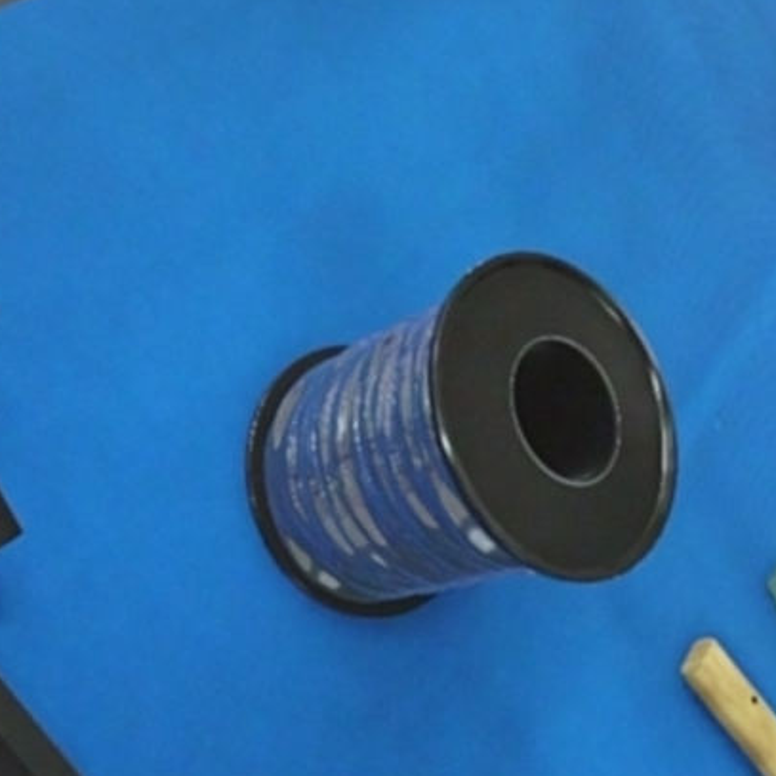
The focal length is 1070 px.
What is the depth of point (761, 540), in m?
0.42
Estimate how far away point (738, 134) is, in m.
0.52
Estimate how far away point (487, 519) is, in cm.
22.8
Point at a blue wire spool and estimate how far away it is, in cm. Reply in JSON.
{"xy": [374, 468], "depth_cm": 25.5}
